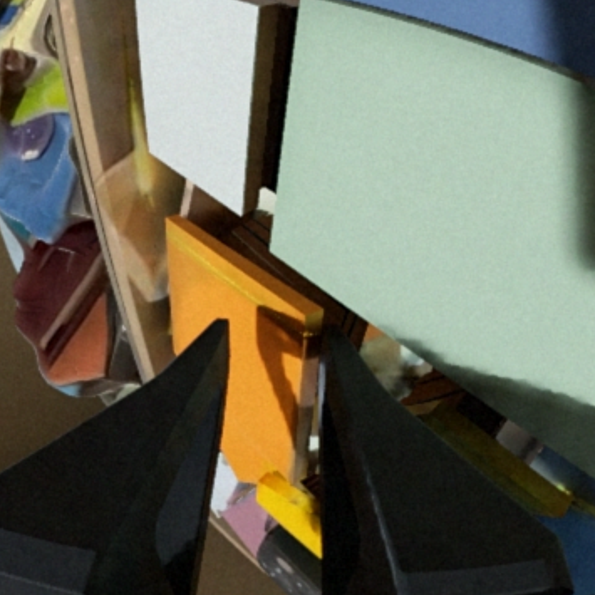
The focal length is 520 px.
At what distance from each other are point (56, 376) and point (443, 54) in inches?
7.91

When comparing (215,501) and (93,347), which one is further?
(215,501)

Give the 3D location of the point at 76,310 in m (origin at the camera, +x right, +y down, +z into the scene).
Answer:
(-0.096, 0.008, 0.211)

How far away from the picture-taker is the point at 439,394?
0.117 meters

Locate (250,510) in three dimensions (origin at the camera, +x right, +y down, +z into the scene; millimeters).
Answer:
(-19, 91, 208)

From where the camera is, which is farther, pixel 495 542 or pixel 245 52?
pixel 245 52

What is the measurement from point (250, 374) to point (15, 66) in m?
0.159

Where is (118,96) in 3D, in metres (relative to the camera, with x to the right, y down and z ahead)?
(-0.051, -0.056, 0.132)

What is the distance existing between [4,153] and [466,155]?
209mm

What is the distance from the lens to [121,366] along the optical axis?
8.72 inches

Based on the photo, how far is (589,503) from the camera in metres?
0.083

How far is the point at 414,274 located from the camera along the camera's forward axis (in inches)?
3.45

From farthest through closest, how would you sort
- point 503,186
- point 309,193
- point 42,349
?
point 42,349, point 309,193, point 503,186

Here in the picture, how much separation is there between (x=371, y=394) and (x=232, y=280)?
0.061 m

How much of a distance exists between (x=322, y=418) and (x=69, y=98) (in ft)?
0.376

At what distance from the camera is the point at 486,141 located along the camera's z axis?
6.8 cm

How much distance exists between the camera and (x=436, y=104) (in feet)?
0.231

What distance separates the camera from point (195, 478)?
0.098m

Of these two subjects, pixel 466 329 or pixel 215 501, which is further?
pixel 215 501

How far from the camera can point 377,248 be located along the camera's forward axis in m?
0.091

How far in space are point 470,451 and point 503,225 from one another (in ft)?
0.146

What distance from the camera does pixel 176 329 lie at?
188mm

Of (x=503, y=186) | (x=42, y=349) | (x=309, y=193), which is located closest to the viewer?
(x=503, y=186)
